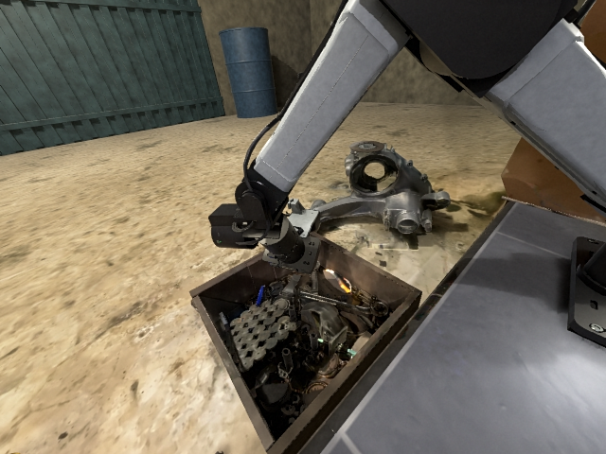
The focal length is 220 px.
(1) Of the ring spanner at <380, 314> and the spot at <408, 430>, which one is farther from the camera? Format: JSON
Solution: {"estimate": "ring spanner at <380, 314>"}
(2) Could you estimate how far the grey perforated plate at <255, 350> is from the camera? Use centimeters. Format: JSON
Solution: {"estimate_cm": 33.6}
(3) Please verify whether the lens is less than 40 centimetres from the grey mechanical casting at <414, 193>. Format: JSON
Solution: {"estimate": false}
(4) Say how far the grey mechanical casting at <414, 193> is from the ring spanner at <380, 314>. Use centimeters. Format: JSON
Solution: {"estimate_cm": 39.6}
(5) Is the spot at <504, 113> more distant from the camera than 10 centimetres? Format: JSON
Solution: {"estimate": true}
(6) Which lies at a shorter distance from the camera: the spot at <250, 286> or the spot at <601, 200>? Format: JSON
Solution: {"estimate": "spot at <601, 200>"}
